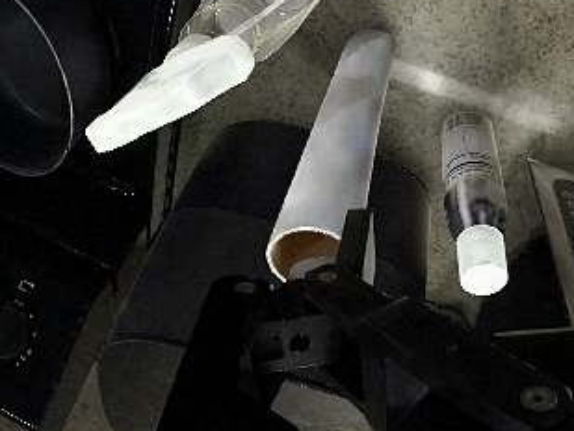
Question: Estimate, in the real 3D scene, the distance from pixel <322, 130> to the paper towel roll at <333, 160>. Answer in cm. Digits only.
Answer: 3.8

Question: what is distance of the paper towel roll at <333, 160> to the camera
Answer in cm. Digits only.
Answer: 28.4

Question: Tell me the distance between pixel <532, 275> and pixel <571, 287>. Answer in cm. Digits only.
Answer: 5.6

Question: Pick the farther one: pixel <320, 225> or pixel <322, 130>.
Answer: pixel <322, 130>

